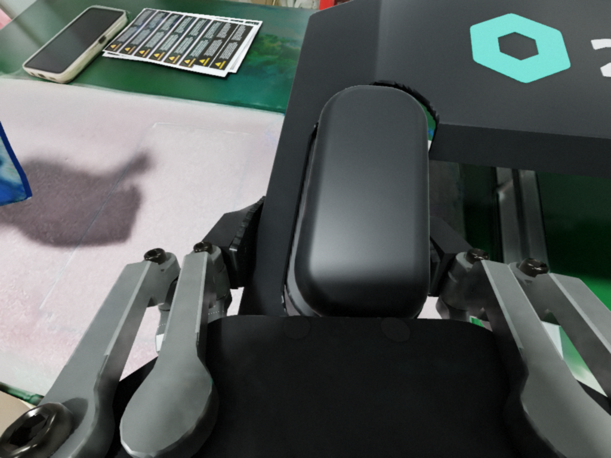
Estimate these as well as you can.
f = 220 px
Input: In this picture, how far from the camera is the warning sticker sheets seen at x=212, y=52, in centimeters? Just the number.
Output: 33.4
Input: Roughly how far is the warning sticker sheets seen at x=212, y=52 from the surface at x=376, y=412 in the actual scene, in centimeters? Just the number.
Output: 44.8
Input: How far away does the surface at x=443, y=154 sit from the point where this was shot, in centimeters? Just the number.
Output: 9.3
